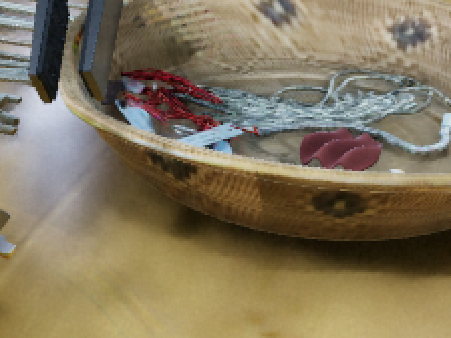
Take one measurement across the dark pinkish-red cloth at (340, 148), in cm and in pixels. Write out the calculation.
True size ≈ 4.3 cm
Edge pixels: (300, 145), (380, 151)
Size in pixels = √((380 − 300)² + (151 − 145)²) = 80 px
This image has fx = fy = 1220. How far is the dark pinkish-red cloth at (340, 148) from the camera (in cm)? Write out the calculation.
Distance = focal length × true size / size in pixels = 1220 × 4.3 / 80 = 65.6 cm
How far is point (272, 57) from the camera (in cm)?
78.6
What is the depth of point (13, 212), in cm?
62.2
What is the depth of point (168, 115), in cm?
68.8
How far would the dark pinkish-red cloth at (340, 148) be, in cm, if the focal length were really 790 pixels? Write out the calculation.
Distance = focal length × true size / size in pixels = 790 × 4.3 / 80 = 42.5 cm
